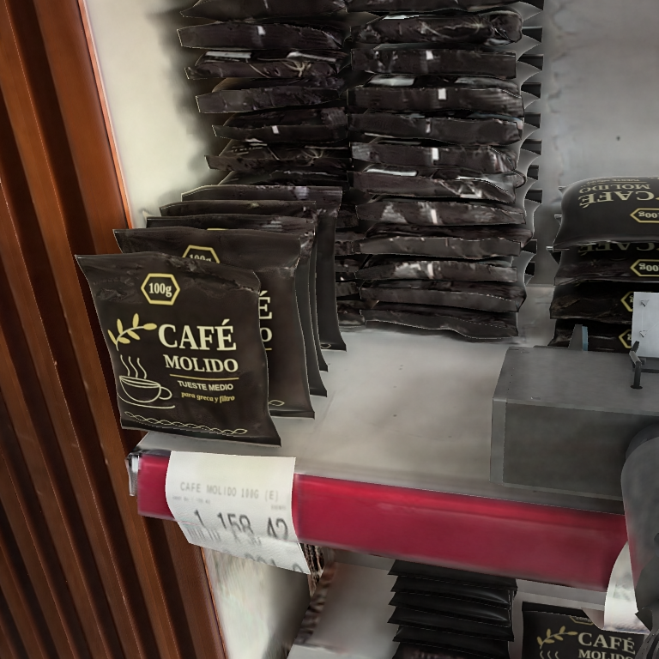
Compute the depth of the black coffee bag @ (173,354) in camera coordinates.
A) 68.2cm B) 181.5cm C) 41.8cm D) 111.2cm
C)
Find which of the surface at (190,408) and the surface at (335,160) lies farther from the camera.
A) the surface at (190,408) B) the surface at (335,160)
B)
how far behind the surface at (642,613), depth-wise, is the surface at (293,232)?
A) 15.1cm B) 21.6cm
B)
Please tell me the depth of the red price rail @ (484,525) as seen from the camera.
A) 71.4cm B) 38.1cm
B)
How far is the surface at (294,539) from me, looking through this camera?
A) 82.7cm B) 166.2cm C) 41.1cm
C)
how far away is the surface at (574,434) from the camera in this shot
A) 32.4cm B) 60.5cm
A)
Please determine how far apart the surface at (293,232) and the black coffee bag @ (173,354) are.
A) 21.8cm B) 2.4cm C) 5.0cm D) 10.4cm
D)
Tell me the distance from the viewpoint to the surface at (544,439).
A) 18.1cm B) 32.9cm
B)
